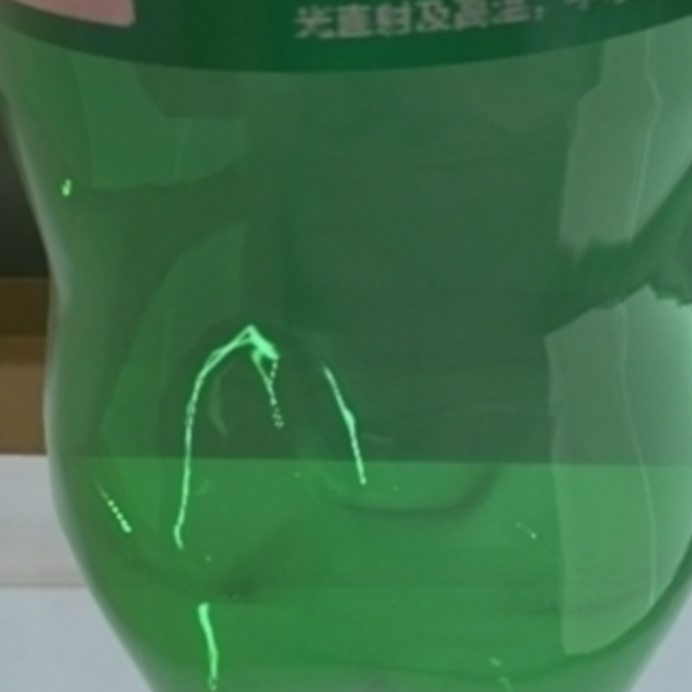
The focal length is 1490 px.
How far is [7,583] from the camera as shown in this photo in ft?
1.89

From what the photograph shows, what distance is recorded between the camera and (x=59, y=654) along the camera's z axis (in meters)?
0.56

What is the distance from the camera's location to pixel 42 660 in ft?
1.84

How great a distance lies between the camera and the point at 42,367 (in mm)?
651

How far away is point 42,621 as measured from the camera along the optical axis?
0.57m

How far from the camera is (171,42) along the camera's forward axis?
91mm

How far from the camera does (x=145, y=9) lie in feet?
0.30

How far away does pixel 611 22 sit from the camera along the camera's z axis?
91 mm
